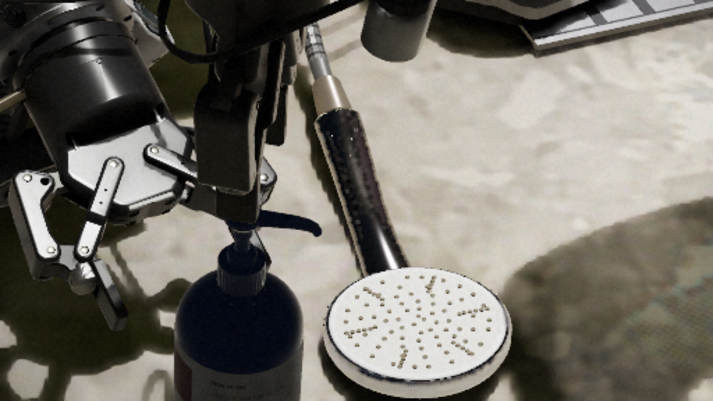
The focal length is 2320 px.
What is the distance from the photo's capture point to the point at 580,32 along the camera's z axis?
167.5cm

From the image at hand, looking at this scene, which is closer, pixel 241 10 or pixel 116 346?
pixel 241 10

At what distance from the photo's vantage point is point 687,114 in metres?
1.631

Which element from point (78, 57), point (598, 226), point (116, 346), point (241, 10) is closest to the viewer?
point (241, 10)

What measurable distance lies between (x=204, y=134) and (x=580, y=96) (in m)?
0.580

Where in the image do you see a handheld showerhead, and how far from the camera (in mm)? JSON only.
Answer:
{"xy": [415, 325], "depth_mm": 1421}

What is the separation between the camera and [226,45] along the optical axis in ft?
3.640

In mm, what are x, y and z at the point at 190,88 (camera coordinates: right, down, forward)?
(-116, -78, 1619)

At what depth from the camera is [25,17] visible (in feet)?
4.426

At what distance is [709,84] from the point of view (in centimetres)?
165.8

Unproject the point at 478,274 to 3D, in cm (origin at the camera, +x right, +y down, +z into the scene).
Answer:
(7.9, 4.8, 149.6)

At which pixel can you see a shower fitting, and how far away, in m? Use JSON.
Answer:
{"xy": [327, 99], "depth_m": 1.555}

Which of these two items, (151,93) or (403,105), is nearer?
(151,93)

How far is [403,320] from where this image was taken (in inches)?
56.09

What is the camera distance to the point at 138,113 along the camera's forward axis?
1353mm

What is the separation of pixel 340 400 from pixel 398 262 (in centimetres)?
11.5

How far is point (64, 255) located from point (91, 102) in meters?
0.091

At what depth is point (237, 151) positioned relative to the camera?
1.112m

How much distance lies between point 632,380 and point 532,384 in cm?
6.3
